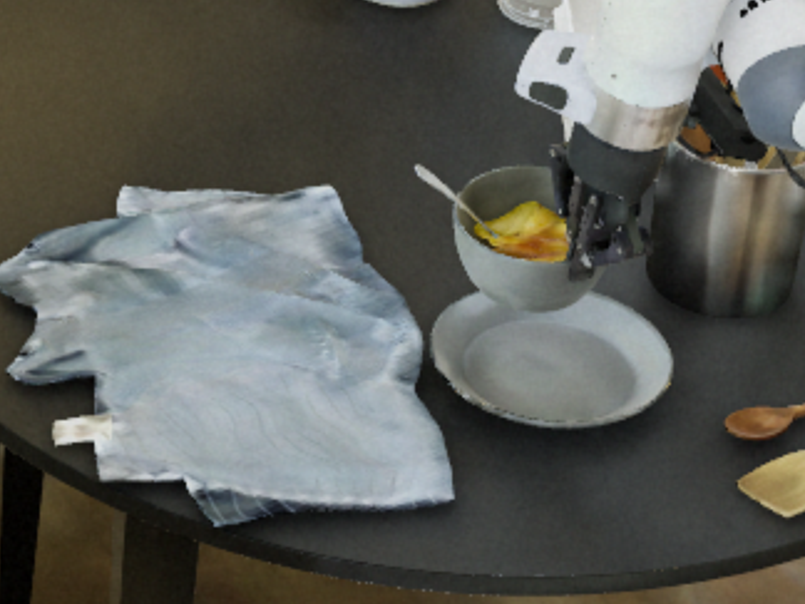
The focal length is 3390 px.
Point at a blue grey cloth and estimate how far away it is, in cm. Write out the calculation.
Position in the image: (294, 381)
Opposite edges: (5, 370), (421, 335)
Size in the image = √((421 − 5)² + (370 − 335)²) = 417 px
True size ≈ 33.5 cm
Depth = focal length × true size ÷ size in the image = 3390 × 33.5 ÷ 417 = 272.3 cm
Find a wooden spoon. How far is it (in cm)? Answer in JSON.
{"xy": [764, 426], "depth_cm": 279.6}
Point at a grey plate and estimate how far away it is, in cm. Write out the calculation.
Position in the image: (632, 366)
Opposite edges: (432, 359), (673, 359)
Size in the image = 673 − 432 = 241 px
True size ≈ 20.2 cm
Depth = focal length × true size ÷ size in the image = 3390 × 20.2 ÷ 241 = 284.1 cm
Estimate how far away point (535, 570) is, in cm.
260.3
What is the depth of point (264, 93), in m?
3.114
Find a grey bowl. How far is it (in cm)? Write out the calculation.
Position in the image: (498, 274)
Opposite edges: (457, 245), (583, 296)
Size in the image = √((583 − 457)² + (296 − 245)²) = 136 px
True size ≈ 11.0 cm
Depth = focal length × true size ÷ size in the image = 3390 × 11.0 ÷ 136 = 274.2 cm
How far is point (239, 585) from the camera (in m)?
3.700
